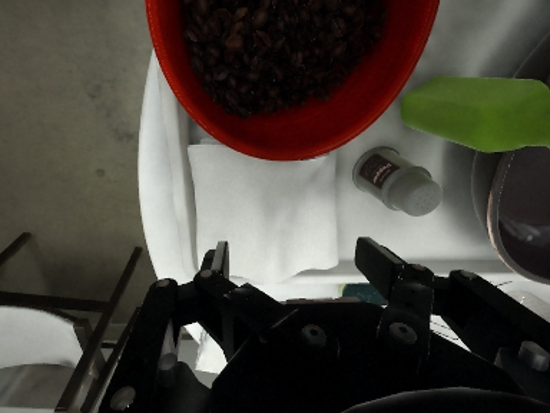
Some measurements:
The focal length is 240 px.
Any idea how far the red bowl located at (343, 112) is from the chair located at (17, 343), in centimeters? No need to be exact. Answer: The distance is about 131 cm.
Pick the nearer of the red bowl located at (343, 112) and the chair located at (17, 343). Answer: The red bowl is closer to the camera.
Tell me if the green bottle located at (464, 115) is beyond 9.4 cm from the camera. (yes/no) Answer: yes
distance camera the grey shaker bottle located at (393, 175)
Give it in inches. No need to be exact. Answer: About 8 in.
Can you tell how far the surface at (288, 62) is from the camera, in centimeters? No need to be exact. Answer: Maybe 18 cm.
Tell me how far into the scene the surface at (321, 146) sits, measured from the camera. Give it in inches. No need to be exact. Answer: Looks like 7 in.
